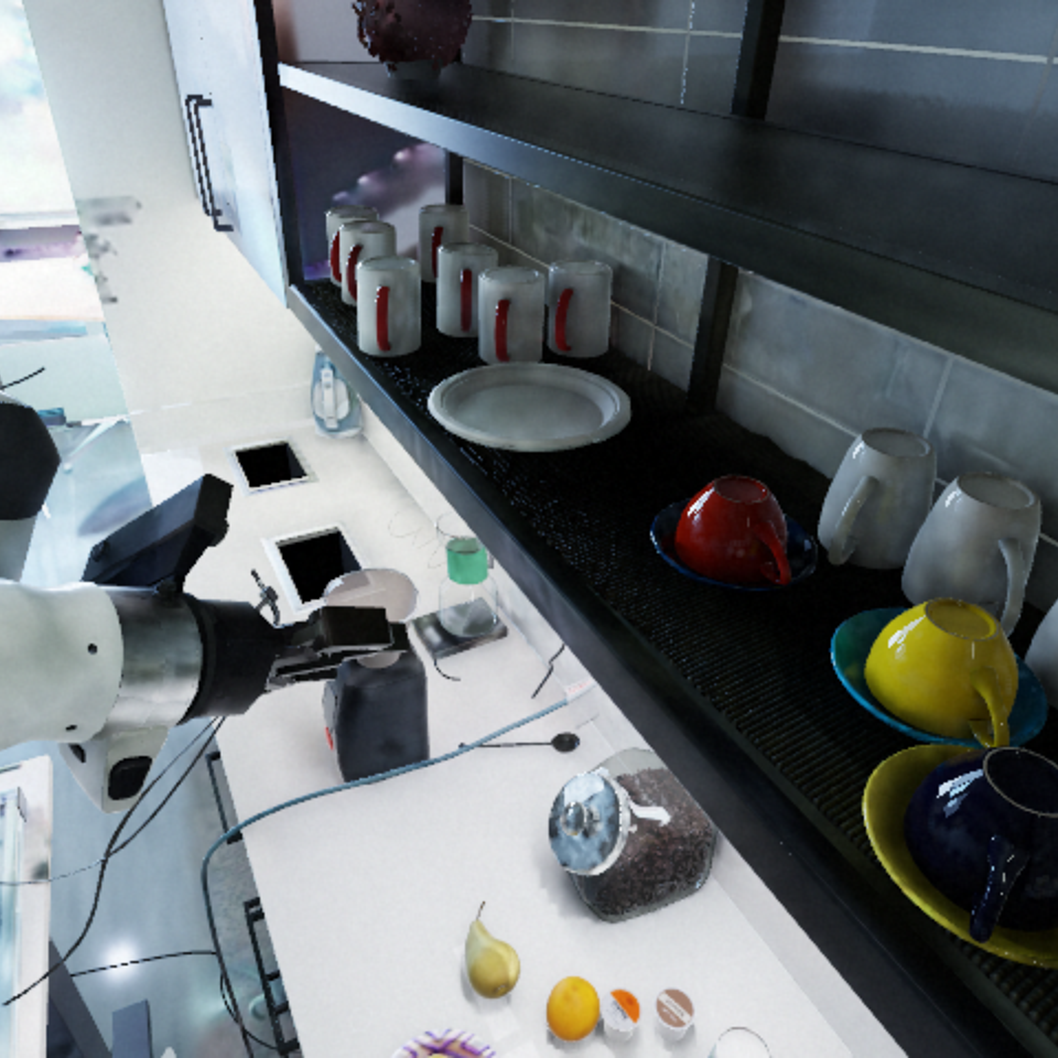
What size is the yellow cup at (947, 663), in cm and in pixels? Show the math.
Physical span ≈ 9.0 cm
Edges: (930, 731), (963, 601)
Apparent span = √((963 - 930)² + (731 - 601)²) = 134 px
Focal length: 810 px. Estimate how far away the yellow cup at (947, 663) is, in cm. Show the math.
Depth = focal length × physical span / apparent span = 810 × 9.0 / 134 = 54.4 cm
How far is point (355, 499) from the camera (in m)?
2.026
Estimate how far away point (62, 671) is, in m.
0.404
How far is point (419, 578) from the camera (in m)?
1.757
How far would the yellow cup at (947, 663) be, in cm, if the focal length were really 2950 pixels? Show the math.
Depth = focal length × physical span / apparent span = 2950 × 9.0 / 134 = 198.1 cm
